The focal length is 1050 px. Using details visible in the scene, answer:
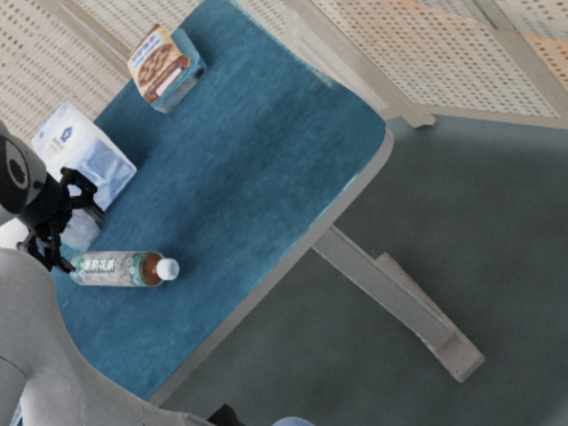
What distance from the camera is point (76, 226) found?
171.5 centimetres

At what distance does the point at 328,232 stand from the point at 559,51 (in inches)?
21.23

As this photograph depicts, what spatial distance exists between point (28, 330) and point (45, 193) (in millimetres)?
364

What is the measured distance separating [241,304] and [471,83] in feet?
3.30

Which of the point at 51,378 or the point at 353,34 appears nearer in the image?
the point at 51,378

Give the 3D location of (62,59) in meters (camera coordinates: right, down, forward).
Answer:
(-0.530, -0.367, 2.504)

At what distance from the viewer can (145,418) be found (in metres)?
1.16

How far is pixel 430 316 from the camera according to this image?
2048mm

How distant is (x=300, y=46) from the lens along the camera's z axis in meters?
2.41

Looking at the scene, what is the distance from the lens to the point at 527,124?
2248 millimetres

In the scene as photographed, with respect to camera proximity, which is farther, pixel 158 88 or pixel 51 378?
pixel 158 88

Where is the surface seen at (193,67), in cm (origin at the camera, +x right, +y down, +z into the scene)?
(-15.3, -24.5, 177.9)

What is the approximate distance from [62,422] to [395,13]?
128.1 cm

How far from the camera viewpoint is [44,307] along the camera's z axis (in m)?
1.08

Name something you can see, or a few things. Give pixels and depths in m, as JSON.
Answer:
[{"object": "drink bottle", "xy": [128, 271], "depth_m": 1.531}]

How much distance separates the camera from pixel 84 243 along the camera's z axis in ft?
5.68

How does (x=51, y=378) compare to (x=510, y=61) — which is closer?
(x=51, y=378)

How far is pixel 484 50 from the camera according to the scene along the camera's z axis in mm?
2062
